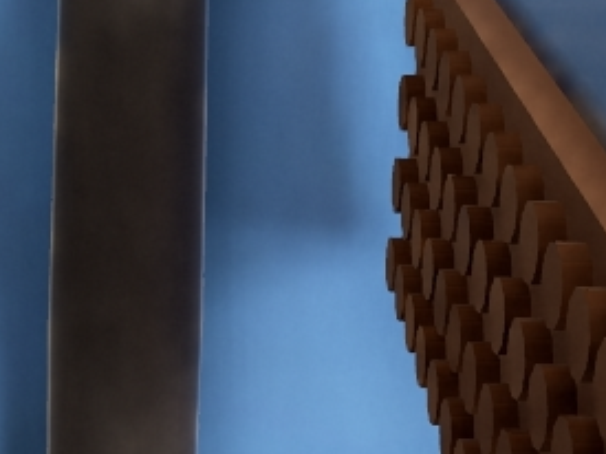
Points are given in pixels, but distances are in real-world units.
### how far away is point column 571, row 186 from point column 232, row 190
5cm

### how far point column 93, row 137 from point column 349, row 444
3cm

### I want to know how far point column 534, row 164 is from point column 320, row 349.
5cm

